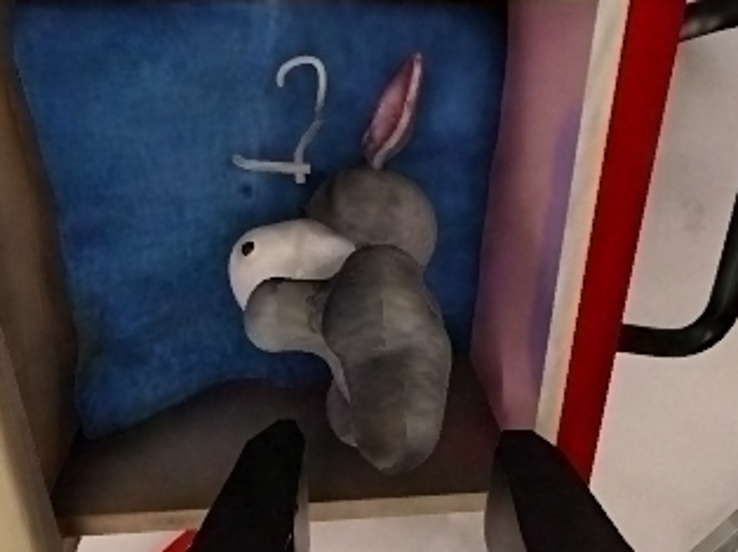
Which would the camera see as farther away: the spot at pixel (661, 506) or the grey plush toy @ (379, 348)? the spot at pixel (661, 506)
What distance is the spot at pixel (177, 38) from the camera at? about 12.9 centimetres
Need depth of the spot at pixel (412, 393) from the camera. about 11.4 centimetres
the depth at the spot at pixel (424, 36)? about 14.0 centimetres
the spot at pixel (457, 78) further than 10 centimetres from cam yes
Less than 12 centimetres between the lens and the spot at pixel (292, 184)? no
